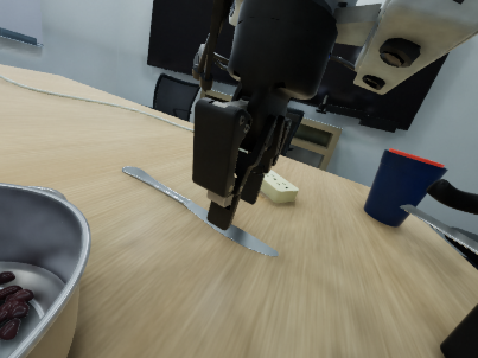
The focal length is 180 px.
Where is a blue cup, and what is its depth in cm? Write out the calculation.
Position in the image: (402, 183)
Edge pixels: (392, 226), (415, 160)
Size in pixels = √((415 − 392)² + (226 − 160)²) = 70 px
True size ≈ 11.8 cm
Depth = focal length × true size / size in pixels = 180 × 11.8 / 70 = 30.3 cm
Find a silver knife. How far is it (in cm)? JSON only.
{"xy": [231, 231], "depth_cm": 18.6}
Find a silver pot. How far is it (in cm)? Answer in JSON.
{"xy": [23, 224], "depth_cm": 9.8}
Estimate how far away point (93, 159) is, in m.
0.246
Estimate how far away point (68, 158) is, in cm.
23.2
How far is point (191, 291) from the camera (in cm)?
12.3
